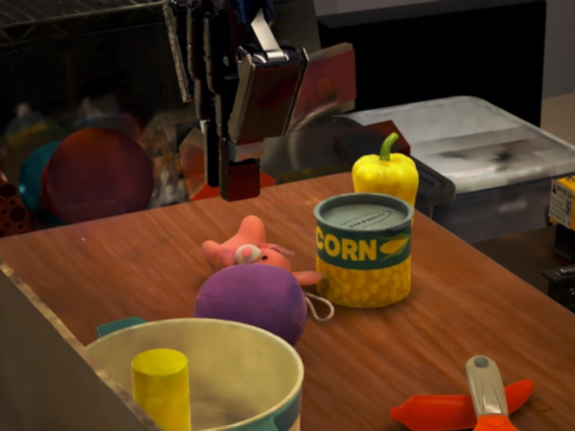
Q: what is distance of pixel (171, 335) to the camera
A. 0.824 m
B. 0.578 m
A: A. 0.824 m
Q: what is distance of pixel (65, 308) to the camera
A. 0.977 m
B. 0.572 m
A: A. 0.977 m
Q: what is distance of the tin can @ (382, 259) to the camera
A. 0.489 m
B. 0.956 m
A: B. 0.956 m
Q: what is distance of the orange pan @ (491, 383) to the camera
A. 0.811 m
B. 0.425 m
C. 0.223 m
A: A. 0.811 m
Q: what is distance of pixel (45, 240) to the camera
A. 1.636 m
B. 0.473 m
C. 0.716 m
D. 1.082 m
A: D. 1.082 m
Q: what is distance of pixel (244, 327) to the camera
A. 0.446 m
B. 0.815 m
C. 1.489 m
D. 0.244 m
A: B. 0.815 m
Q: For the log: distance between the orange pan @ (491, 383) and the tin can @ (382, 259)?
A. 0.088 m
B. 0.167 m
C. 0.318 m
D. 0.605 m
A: B. 0.167 m
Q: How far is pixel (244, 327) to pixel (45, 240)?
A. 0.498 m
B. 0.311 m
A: B. 0.311 m
